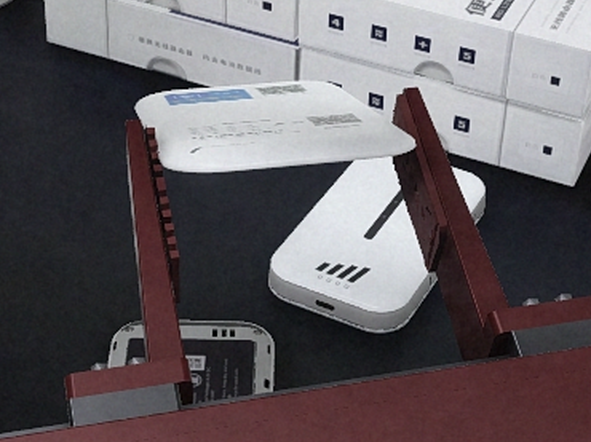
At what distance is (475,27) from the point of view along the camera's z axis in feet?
2.07

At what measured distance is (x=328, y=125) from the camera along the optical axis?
362 mm

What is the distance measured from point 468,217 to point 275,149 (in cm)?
5.0

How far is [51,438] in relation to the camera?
11.55 inches

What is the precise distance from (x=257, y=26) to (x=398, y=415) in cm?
40.7

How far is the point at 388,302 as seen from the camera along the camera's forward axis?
0.57 meters

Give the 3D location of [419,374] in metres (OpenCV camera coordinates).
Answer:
(0.027, 0.033, 0.307)

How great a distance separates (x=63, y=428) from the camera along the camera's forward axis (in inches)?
11.62

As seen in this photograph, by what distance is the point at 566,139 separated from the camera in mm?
643

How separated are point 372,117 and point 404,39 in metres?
0.29

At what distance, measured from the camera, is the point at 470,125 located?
25.99 inches

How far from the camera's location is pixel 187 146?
0.35m

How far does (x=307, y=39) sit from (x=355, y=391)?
38.9 cm

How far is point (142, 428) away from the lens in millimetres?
296

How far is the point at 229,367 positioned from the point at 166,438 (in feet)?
0.79

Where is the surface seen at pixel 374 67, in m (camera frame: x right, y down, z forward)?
(0.037, -0.072, 0.665)

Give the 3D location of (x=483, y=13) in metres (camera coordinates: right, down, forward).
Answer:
(0.084, -0.093, 0.636)

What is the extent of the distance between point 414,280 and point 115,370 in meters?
0.29
